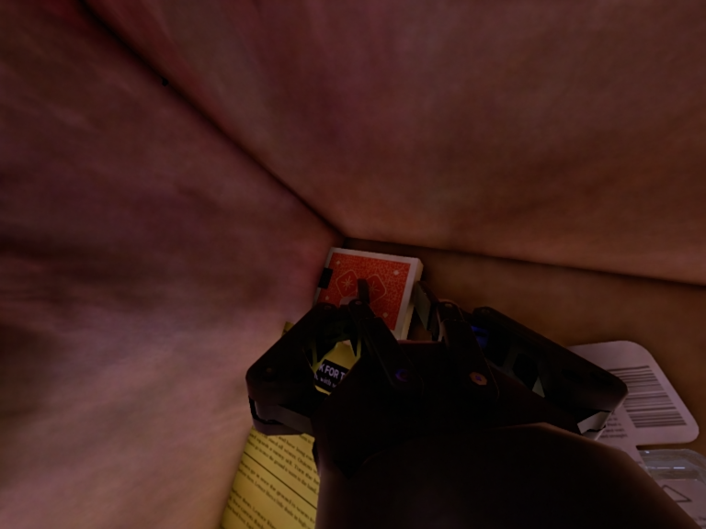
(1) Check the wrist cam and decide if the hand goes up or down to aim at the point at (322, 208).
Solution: up
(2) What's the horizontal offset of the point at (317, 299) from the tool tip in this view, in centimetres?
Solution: left 6.4 cm
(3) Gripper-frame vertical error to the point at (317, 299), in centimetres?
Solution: down 2.3 cm
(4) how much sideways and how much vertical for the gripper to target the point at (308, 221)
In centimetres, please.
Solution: left 6.8 cm and up 5.1 cm
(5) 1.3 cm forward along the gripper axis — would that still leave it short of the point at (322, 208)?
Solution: yes
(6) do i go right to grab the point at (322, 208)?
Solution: no
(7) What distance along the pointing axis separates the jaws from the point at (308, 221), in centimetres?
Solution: 2.6 cm
